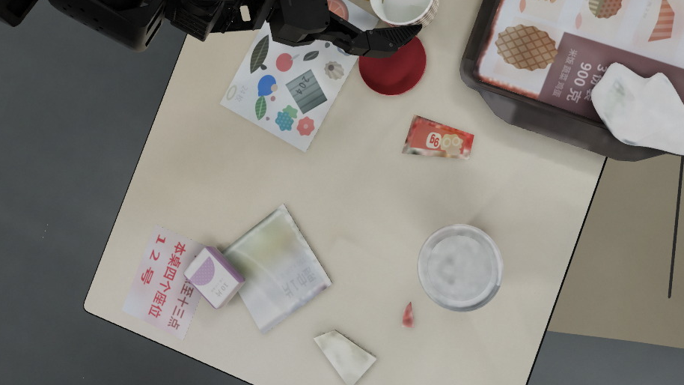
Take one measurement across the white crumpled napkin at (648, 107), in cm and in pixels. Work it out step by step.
Real span ≈ 8.8 cm
Edges: (640, 146), (656, 73)
Apparent span = √((656 − 640)² + (146 − 73)²) = 75 px
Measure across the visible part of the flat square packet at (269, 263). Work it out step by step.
Real span ≈ 12.1 cm
Edges: (249, 229), (297, 309)
Apparent span = √((297 − 249)² + (309 − 229)²) = 93 px
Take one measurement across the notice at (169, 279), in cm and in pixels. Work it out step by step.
Real span ≈ 12.7 cm
Edges: (152, 324), (187, 237)
Apparent span = √((187 − 152)² + (324 − 237)²) = 94 px
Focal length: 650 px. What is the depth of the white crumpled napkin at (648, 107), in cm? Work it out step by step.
Distance = focal length × real span ÷ apparent span = 650 × 8.8 ÷ 75 = 76.3 cm
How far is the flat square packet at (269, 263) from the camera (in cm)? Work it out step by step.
Distance = focal length × real span ÷ apparent span = 650 × 12.1 ÷ 93 = 84.6 cm
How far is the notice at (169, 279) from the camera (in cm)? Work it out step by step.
Distance = focal length × real span ÷ apparent span = 650 × 12.7 ÷ 94 = 87.8 cm
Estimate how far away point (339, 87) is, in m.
0.860
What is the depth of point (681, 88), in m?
0.761
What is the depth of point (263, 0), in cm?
68.4
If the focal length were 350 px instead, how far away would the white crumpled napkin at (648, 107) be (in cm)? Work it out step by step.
Distance = focal length × real span ÷ apparent span = 350 × 8.8 ÷ 75 = 41.1 cm
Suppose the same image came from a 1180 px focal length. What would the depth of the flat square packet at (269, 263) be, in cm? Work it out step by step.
Distance = focal length × real span ÷ apparent span = 1180 × 12.1 ÷ 93 = 153.5 cm
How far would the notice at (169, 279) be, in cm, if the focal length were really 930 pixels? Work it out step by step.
Distance = focal length × real span ÷ apparent span = 930 × 12.7 ÷ 94 = 125.6 cm
